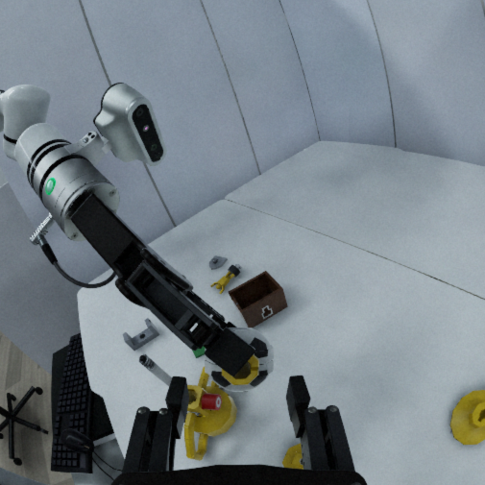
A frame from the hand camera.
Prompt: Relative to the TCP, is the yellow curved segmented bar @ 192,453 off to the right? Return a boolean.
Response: false

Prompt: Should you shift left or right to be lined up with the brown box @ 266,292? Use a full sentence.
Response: To center on the brown box @ 266,292, the arm must translate right.

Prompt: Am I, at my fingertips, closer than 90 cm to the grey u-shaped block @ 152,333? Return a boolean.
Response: true

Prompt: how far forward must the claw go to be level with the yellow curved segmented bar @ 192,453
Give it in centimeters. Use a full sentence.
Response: The gripper's remaining advance to be level with the yellow curved segmented bar @ 192,453 is 5.6 cm.

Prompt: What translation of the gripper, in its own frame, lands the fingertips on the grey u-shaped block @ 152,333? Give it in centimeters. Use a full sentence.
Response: The hand-frame displacement from the fingertips to the grey u-shaped block @ 152,333 is 16.3 cm left, 18.0 cm down and 29.2 cm forward.

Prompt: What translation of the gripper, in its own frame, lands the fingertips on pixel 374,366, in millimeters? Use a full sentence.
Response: In the end effector's own frame, reaching pixel 374,366 takes a move of 191 mm right, 134 mm down and 133 mm forward.

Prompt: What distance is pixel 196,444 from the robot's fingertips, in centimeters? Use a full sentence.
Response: Pixel 196,444 lies roughly 25.5 cm from the fingertips.

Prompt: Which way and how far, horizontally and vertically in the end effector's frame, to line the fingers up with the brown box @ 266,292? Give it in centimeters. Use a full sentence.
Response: In gripper coordinates, pointing the fingers straight at the brown box @ 266,292 calls for a shift of 5.7 cm right and 10.1 cm down.

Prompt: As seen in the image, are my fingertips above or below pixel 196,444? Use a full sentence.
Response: In the image, the fingertips are above pixel 196,444.

